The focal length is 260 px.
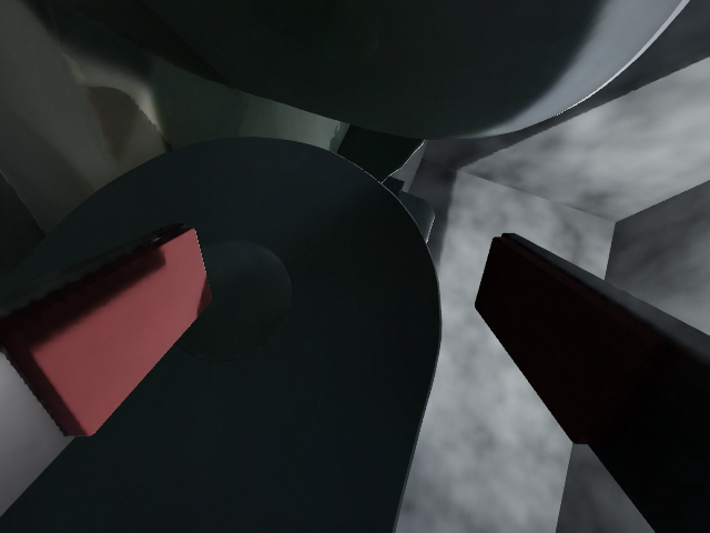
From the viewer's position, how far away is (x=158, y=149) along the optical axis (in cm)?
13.0

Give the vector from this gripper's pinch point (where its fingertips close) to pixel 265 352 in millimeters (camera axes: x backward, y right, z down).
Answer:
(-12, -27, 28)

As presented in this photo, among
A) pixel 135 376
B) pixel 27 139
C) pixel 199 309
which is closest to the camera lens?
pixel 135 376

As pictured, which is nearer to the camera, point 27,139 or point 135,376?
point 135,376

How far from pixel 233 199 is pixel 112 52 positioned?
69mm

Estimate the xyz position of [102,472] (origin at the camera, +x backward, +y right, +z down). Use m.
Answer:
(-0.074, -0.072, 0.059)

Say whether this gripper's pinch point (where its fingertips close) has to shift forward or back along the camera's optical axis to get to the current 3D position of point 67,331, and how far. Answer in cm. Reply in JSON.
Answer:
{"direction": "back", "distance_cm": 3.7}

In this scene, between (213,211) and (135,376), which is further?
(213,211)

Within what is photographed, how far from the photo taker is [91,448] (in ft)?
0.250

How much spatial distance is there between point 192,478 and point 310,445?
3.4 centimetres

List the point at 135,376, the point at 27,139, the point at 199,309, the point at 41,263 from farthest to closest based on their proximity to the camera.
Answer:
the point at 27,139
the point at 41,263
the point at 199,309
the point at 135,376

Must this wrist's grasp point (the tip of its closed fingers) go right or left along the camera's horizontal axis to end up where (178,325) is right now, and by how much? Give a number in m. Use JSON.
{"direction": "left", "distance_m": 0.041}

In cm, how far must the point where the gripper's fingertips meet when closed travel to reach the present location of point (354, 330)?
2.7

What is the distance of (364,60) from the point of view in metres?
0.088

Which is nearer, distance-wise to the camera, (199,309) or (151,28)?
(199,309)

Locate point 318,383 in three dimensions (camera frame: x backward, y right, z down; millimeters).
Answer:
(-85, -12, 38)

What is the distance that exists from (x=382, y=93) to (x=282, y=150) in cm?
5.1

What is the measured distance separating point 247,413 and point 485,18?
120 millimetres

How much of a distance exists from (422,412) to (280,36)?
0.137 metres

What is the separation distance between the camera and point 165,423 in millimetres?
79

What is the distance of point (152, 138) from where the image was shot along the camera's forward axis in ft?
0.412

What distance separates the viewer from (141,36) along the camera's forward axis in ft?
0.351

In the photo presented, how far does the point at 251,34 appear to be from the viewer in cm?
9.8

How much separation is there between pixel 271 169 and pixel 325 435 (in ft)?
0.350

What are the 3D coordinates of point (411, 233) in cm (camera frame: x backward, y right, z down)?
(-10.7, 2.3, -1.3)

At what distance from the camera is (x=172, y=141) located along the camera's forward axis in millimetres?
136

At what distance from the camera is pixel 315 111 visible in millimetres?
151
